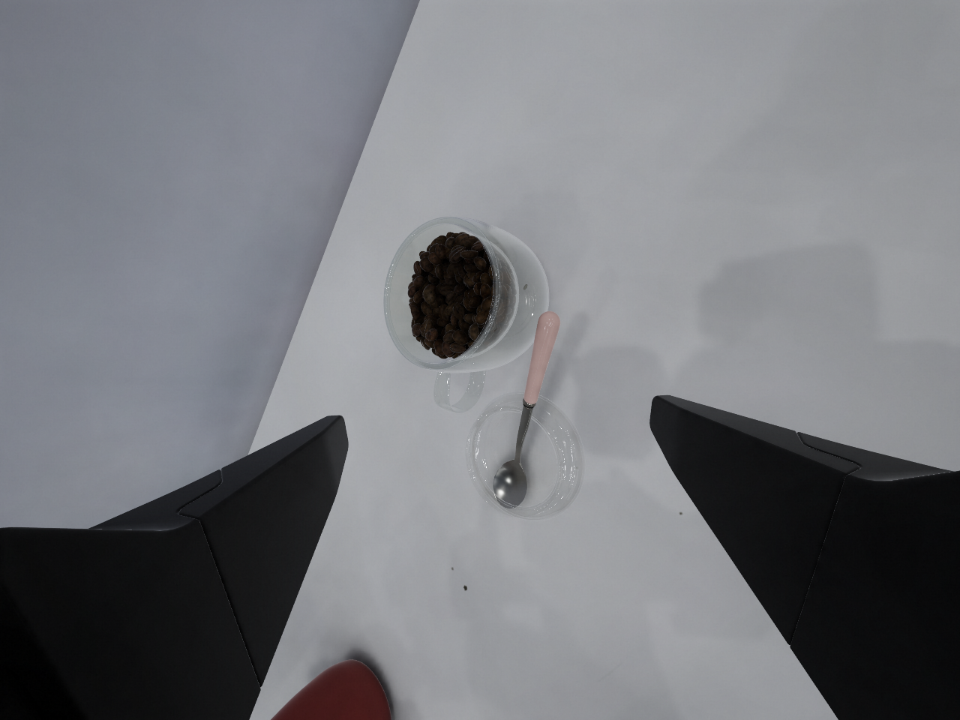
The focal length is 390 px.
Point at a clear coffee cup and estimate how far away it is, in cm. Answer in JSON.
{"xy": [501, 343], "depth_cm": 21.6}
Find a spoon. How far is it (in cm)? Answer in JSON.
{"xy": [513, 482], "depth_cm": 28.4}
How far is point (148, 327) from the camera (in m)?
0.367
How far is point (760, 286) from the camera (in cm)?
20.1
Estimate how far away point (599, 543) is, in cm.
25.1
